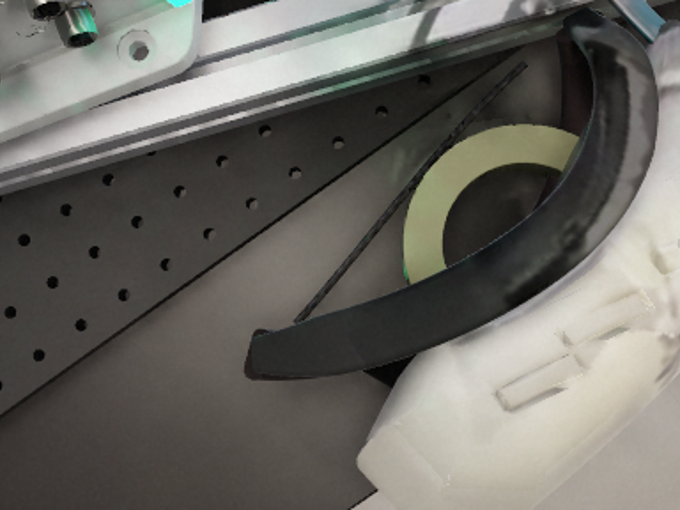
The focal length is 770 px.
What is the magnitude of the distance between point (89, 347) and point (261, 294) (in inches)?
3.41

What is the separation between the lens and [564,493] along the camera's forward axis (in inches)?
42.43

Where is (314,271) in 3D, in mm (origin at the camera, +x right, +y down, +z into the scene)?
(-13, 8, 382)

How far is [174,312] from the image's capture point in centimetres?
38.3

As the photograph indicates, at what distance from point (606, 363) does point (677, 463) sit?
2.982 ft

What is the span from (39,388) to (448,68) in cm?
25.3

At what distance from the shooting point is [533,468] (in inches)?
11.45

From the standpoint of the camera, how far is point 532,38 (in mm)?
364

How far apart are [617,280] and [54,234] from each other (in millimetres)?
257

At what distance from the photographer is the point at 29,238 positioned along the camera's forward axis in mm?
386

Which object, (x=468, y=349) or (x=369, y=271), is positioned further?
(x=369, y=271)

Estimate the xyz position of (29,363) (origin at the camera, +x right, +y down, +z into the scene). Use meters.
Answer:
(-0.151, 0.053, 0.371)

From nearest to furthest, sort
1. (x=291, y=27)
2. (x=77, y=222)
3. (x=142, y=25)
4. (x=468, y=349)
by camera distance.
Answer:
(x=468, y=349) → (x=142, y=25) → (x=291, y=27) → (x=77, y=222)

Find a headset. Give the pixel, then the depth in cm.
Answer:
(463, 351), 28.8 cm

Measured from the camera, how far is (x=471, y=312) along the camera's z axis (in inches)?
11.20

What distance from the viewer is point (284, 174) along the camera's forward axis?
0.373 metres

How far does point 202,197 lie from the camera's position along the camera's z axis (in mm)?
373

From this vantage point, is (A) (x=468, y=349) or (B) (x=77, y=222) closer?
(A) (x=468, y=349)
